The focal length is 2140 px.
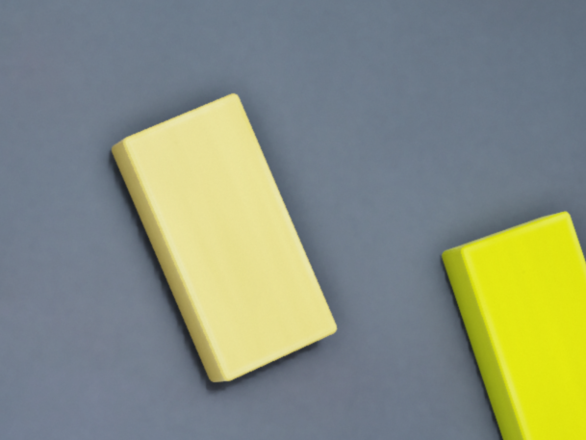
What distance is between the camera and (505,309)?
515mm

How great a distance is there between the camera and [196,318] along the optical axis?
49.5 cm

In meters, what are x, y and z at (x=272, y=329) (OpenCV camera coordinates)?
(-0.005, 0.026, 0.498)

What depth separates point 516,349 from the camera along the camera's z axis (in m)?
0.515

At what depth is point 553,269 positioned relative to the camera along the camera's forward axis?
0.520m

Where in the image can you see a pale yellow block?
[227,261]

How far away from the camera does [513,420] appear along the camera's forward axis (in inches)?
20.34

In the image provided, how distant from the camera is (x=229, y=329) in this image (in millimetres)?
495

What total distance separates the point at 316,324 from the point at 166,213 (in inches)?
1.73

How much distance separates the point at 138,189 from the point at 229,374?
0.157ft

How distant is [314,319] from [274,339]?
11mm

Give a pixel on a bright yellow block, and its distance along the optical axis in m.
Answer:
(527, 354), 0.516 m

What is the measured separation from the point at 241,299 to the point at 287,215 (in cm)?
2.3

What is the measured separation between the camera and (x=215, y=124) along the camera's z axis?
1.637 ft

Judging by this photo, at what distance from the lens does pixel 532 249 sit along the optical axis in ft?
1.701

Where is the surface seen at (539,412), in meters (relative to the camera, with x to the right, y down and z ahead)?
(0.059, 0.046, 0.515)
